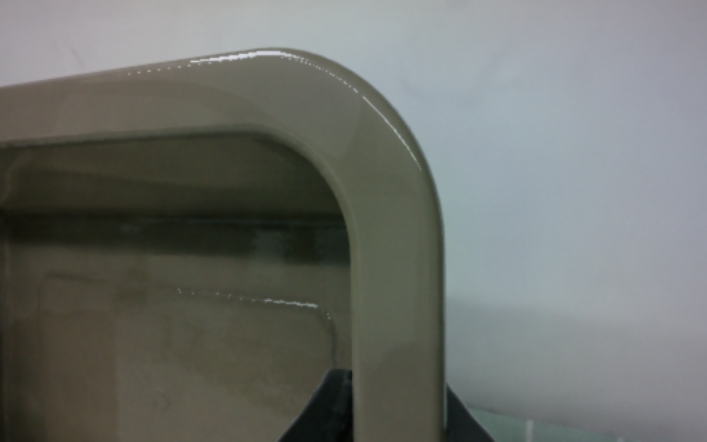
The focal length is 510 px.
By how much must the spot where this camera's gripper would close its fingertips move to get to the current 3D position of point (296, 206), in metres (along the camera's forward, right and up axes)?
(0.053, -0.027, 0.046)

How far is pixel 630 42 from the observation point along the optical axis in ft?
0.71

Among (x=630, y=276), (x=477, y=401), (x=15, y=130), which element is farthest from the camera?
(x=477, y=401)

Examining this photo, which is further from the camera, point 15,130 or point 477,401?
point 477,401

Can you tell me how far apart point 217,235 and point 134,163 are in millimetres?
85

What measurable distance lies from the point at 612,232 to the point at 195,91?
22.1cm

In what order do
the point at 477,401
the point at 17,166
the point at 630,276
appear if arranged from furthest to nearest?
the point at 477,401 > the point at 630,276 > the point at 17,166

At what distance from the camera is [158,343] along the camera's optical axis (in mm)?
224

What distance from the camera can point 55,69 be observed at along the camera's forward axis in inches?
13.65

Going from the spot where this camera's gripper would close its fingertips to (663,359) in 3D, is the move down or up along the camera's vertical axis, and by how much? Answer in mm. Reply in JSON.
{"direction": "down", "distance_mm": 30}

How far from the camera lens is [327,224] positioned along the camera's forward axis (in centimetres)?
18.3

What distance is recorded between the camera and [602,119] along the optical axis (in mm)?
231

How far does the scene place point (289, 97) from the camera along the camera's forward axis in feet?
0.28

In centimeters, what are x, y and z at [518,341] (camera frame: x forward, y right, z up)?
(29.2, 9.4, -6.9)

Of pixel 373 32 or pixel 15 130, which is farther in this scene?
pixel 373 32

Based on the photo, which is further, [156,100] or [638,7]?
[638,7]

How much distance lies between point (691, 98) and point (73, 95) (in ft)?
0.75

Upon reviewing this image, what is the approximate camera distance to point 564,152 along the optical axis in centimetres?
24.3

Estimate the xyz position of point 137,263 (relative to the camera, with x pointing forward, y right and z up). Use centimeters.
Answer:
(22.9, -9.6, -1.9)

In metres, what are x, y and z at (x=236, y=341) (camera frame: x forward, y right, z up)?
(0.204, -0.046, -0.048)

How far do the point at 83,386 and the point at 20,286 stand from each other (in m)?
0.07

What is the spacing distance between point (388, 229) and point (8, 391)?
296 millimetres

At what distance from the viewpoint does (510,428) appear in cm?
30.1

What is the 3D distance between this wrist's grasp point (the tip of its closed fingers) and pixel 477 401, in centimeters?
22.7

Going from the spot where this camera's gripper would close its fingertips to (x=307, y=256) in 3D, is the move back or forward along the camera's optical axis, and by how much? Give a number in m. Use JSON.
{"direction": "forward", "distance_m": 0.072}

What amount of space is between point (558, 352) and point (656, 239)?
83 millimetres

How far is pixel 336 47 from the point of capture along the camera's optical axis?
26.5 cm
